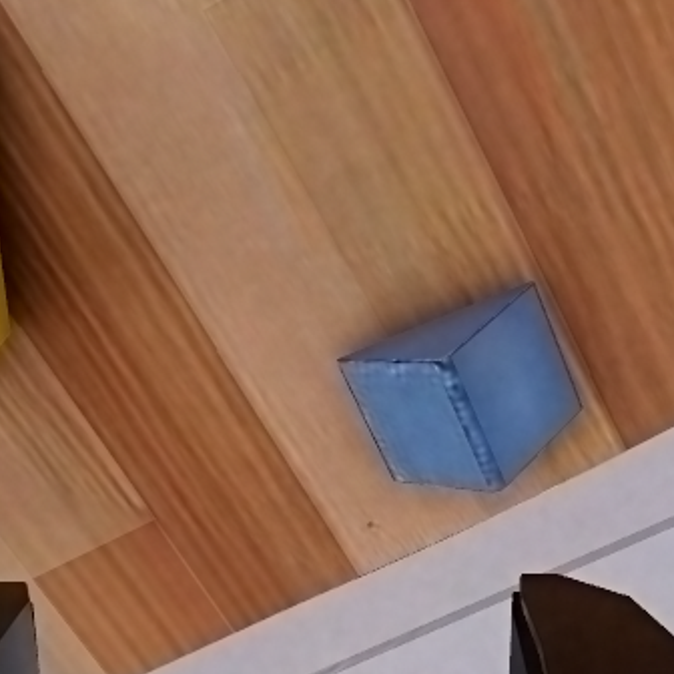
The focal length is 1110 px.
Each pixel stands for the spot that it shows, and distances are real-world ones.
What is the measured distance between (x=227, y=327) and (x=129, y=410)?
0.086ft

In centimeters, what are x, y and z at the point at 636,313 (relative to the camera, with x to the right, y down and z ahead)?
(5.7, -0.4, 20.8)

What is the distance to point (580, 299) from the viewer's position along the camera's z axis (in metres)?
0.207

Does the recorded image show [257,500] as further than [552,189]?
Yes

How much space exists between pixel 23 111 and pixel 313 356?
68 mm

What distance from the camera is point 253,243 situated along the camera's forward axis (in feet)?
0.670

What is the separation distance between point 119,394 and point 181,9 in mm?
73

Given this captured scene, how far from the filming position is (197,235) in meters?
0.204

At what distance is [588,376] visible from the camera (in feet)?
0.699

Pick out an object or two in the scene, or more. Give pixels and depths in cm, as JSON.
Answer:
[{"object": "blue block", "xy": [478, 382], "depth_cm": 19.5}]

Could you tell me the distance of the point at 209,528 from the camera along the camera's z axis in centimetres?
22.6

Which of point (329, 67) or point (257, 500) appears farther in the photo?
point (257, 500)

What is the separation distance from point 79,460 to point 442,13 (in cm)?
11.0

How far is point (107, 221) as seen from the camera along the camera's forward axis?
0.666 feet

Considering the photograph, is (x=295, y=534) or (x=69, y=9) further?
(x=295, y=534)

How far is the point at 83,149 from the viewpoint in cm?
19.8

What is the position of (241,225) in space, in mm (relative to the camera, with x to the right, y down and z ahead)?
(-17, -20, 203)

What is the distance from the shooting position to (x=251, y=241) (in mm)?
204
